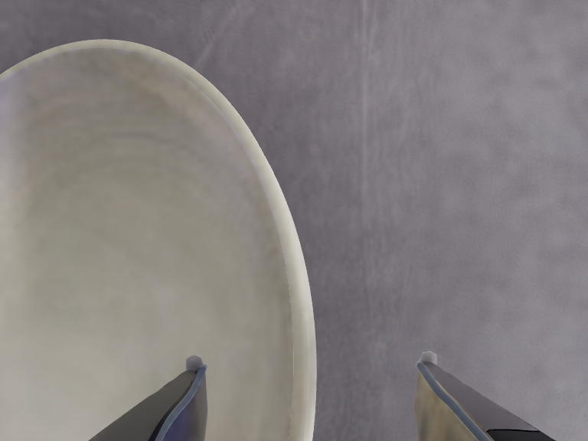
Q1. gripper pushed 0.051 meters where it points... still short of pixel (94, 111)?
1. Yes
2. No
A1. 1.

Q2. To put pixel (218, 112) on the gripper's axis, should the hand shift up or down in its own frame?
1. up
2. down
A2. 1.

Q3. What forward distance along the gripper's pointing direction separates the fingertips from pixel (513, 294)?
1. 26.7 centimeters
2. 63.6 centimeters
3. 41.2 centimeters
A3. 1.

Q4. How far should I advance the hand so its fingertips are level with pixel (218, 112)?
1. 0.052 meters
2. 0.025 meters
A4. 1.

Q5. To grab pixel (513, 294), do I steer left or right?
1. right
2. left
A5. 1.

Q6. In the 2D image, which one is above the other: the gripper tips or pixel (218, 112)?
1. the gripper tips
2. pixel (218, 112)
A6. 2.

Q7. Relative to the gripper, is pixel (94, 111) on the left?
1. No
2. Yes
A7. 2.

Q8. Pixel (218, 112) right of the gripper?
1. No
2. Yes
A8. 1.

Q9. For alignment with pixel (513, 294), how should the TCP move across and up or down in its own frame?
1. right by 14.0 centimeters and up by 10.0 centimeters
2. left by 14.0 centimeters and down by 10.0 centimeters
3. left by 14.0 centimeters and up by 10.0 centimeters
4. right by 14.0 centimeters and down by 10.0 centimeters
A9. 4.

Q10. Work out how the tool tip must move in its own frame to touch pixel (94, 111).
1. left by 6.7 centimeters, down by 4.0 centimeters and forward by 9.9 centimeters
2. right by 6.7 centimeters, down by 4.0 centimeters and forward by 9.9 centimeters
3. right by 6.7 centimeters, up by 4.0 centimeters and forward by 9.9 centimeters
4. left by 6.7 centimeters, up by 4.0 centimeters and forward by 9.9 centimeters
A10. 4.

